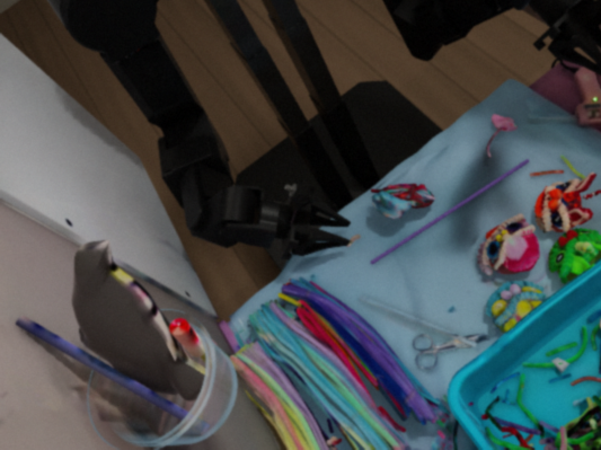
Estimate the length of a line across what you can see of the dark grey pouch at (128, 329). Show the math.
True size: about 5.6 cm
Opposite edges: (97, 354), (158, 308)
Apparent size = sqrt((158 - 97)^2 + (354 - 308)^2) = 76 px
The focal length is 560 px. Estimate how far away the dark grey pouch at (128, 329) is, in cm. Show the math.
Depth = focal length * true size / apparent size = 560 * 5.6 / 76 = 41.3 cm
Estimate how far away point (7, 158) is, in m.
0.570
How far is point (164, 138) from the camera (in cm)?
104.5
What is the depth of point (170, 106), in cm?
91.5
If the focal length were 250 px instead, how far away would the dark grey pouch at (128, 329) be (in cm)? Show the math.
Depth = focal length * true size / apparent size = 250 * 5.6 / 76 = 18.4 cm
